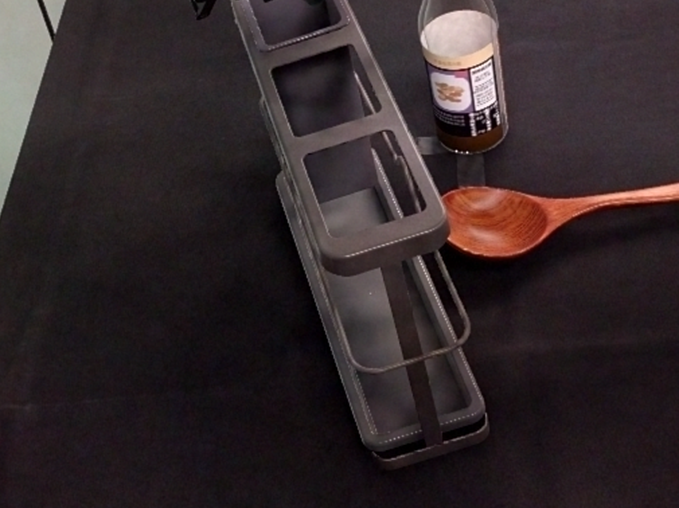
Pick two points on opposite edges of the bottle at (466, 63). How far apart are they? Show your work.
Physical size ≈ 4.5 cm
Opposite edges: (426, 71), (499, 58)
Size in pixels = √((499 - 426)² + (71 - 58)²) = 74 px
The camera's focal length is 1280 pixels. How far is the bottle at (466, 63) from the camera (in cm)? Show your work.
Depth = focal length · physical size / size in pixels = 1280 · 4.5 / 74 = 77.8 cm
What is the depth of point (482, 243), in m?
0.764
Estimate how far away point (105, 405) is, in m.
0.752
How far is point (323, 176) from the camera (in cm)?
74.8
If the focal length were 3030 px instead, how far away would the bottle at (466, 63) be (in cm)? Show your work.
Depth = focal length · physical size / size in pixels = 3030 · 4.5 / 74 = 184.3 cm
